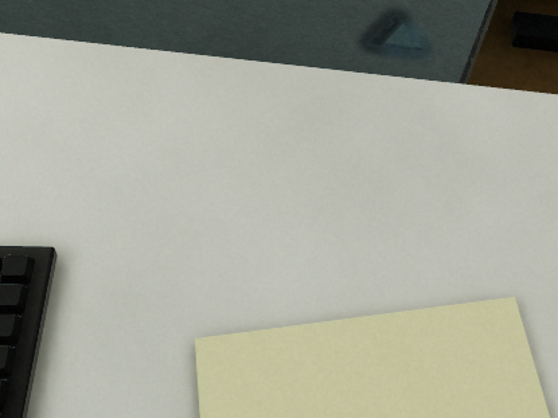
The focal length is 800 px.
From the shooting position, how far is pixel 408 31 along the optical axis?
0.93 m

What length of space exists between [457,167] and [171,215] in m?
0.21

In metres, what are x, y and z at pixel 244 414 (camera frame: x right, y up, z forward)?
(-0.018, -0.120, 0.484)

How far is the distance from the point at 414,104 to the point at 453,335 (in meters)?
0.19

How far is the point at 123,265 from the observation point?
537mm

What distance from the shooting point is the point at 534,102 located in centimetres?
61.4

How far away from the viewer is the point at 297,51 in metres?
1.00

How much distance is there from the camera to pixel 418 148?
23.19 inches

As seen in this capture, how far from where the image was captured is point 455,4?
879 millimetres

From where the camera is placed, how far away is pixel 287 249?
546mm

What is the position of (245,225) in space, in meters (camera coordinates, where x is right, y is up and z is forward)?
(-0.021, -0.010, 0.554)

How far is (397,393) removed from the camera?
0.49 m

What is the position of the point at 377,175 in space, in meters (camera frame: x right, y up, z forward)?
(0.073, 0.025, 0.576)

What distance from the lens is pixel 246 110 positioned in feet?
1.97
